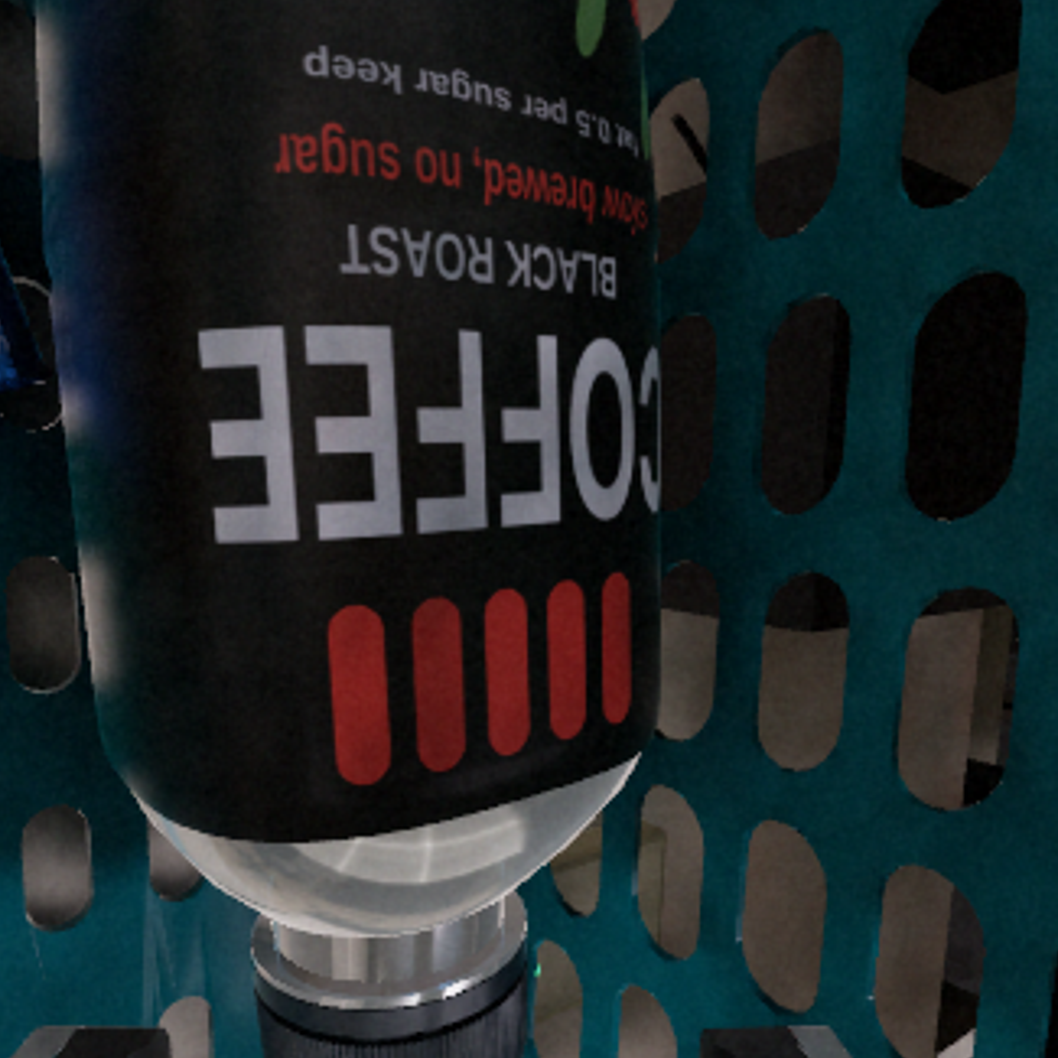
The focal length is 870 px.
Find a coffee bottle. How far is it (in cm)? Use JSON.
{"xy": [346, 180], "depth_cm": 7.4}
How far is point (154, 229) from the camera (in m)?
0.075
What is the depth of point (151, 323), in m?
0.077
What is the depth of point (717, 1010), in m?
0.126
